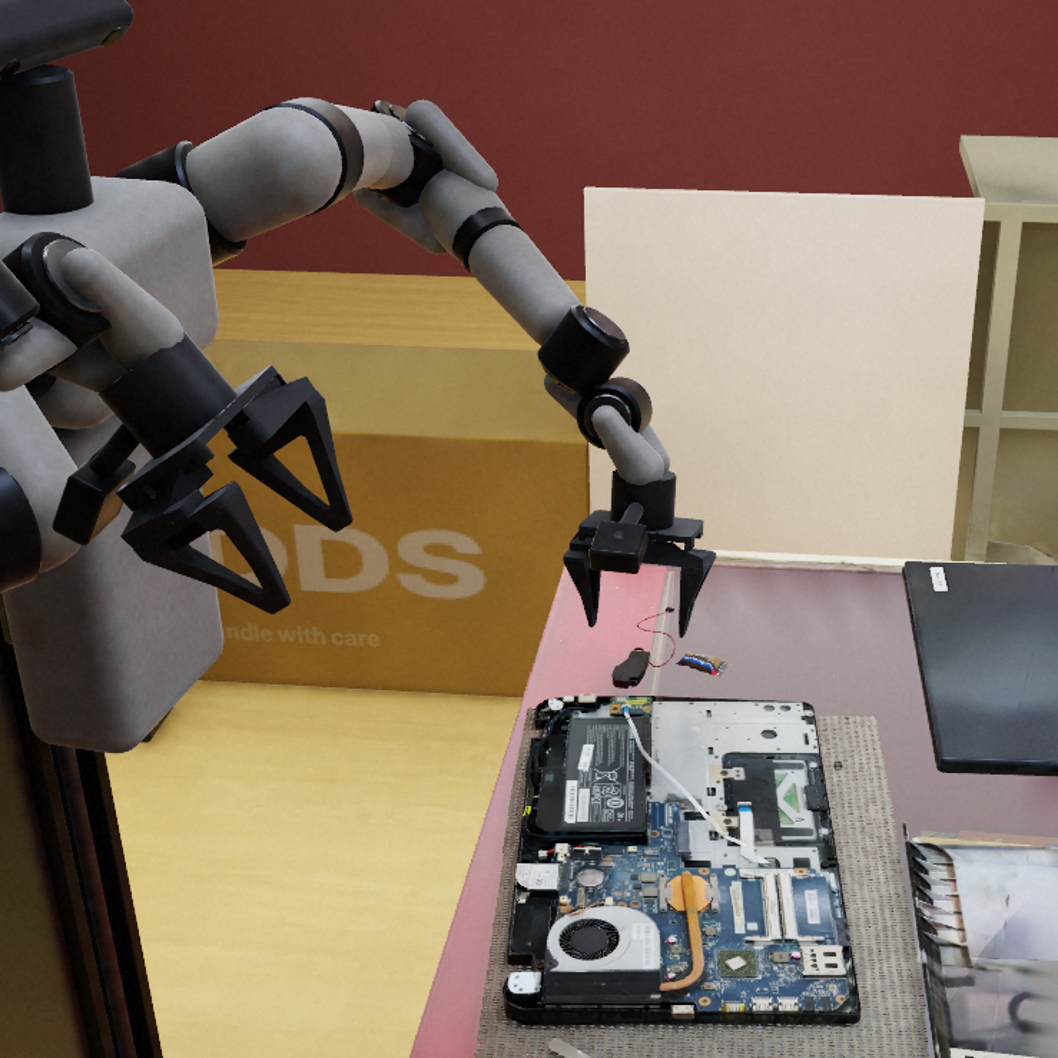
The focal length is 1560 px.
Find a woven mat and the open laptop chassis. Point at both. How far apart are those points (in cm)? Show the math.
Woven mat: pixel (783, 1038), depth ≈ 103.3 cm
Open laptop chassis: pixel (673, 929), depth ≈ 111.0 cm
Gap across the image ≈ 8.9 cm
Depth gap = 111.0 - 103.3 = 7.7 cm
Total distance = √(gap across the image² + depth gap²) = √(8.9² + 7.7²) = 11.8 cm
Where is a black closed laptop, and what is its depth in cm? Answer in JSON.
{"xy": [1008, 677], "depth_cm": 137.7}
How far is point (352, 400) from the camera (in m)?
2.90
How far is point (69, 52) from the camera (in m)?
1.05
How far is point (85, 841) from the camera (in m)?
1.36
